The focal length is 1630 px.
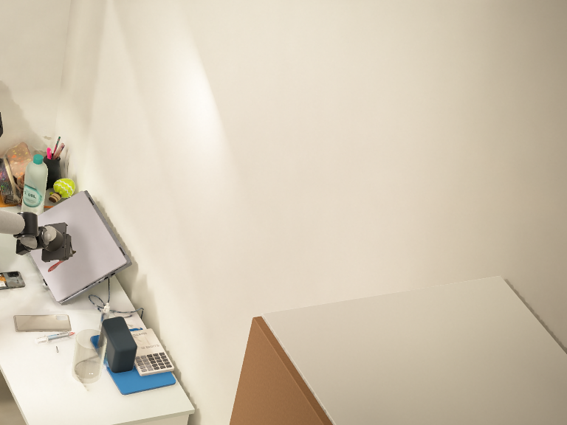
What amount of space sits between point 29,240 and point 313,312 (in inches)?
57.69

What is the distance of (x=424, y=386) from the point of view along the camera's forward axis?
2.721 meters

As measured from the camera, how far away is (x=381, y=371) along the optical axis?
8.963 feet

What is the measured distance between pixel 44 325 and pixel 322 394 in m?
1.999

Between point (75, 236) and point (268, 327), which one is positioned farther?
point (75, 236)

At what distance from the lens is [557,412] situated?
2.728 m

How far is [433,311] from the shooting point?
2.895 m

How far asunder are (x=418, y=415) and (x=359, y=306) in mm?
279

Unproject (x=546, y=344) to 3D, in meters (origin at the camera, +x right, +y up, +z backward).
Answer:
(0.465, -0.233, -2.876)

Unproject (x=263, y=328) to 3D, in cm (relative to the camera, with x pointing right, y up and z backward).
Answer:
(-3.3, -19.8, -277.3)

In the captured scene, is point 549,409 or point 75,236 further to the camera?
point 75,236

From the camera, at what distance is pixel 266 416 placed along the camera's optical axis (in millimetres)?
2791

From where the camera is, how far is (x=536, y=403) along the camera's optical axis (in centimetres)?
273.6

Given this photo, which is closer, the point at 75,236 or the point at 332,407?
the point at 332,407

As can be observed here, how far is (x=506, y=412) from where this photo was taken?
2.705m

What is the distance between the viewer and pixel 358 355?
275.6 cm

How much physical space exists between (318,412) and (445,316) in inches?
14.77
